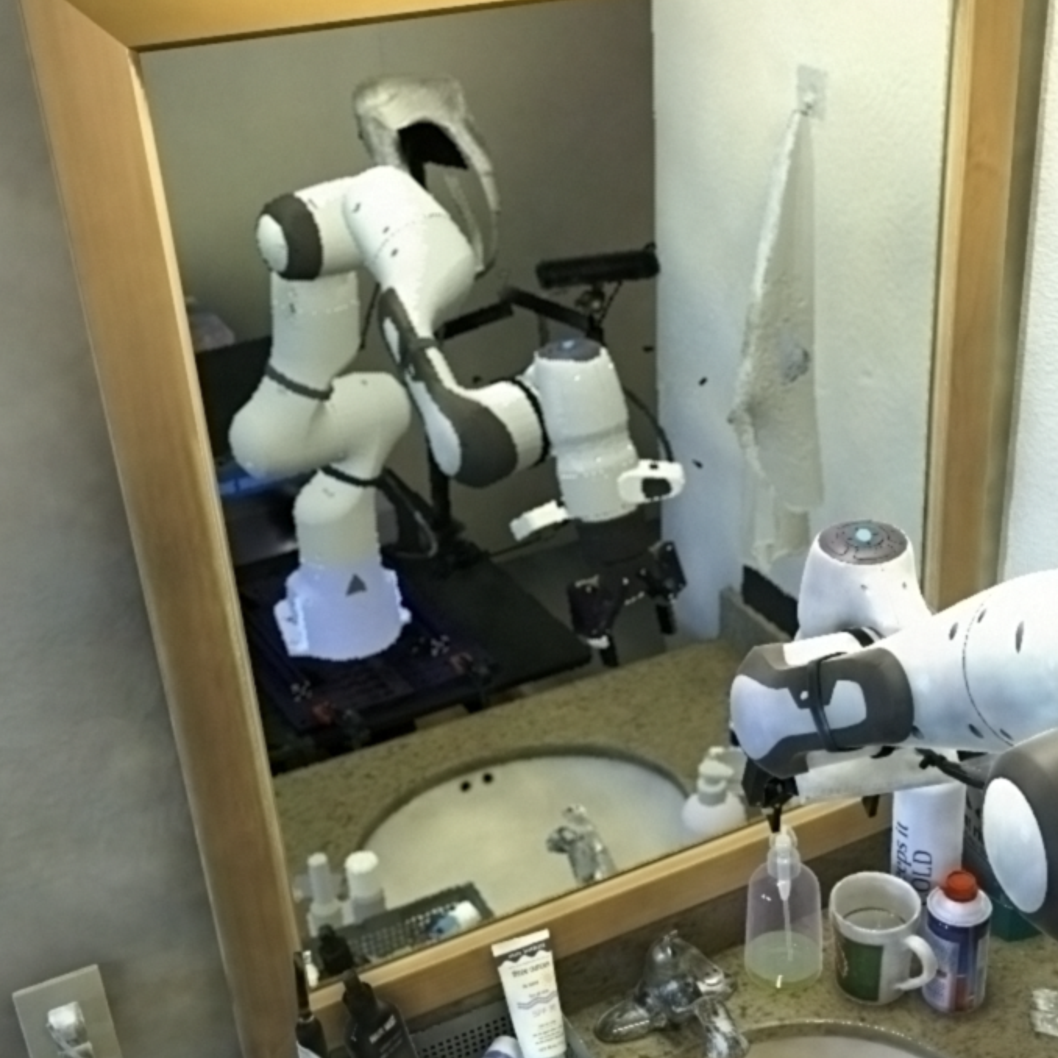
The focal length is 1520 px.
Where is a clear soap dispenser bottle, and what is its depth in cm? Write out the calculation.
Location: (788, 919)
Endpoints: (746, 926), (821, 926)
Size in pixels = 821 - 746 = 75 px
Real size ≈ 7.8 cm
Depth = focal length · real size / size in pixels = 1520 · 7.8 / 75 = 158.1 cm
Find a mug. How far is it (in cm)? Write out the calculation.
Location: (859, 972)
Endpoints: (876, 872), (889, 1001)
Size in pixels = √((889 - 876)² + (1001 - 872)²) = 130 px
Real size ≈ 13.1 cm
Depth = focal length · real size / size in pixels = 1520 · 13.1 / 130 = 153.2 cm
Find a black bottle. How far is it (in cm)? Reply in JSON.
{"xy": [372, 1054], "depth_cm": 141.6}
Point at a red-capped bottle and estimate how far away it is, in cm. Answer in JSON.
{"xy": [955, 982], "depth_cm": 154.1}
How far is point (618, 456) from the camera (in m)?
1.358
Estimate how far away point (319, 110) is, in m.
1.113
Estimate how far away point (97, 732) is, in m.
1.225
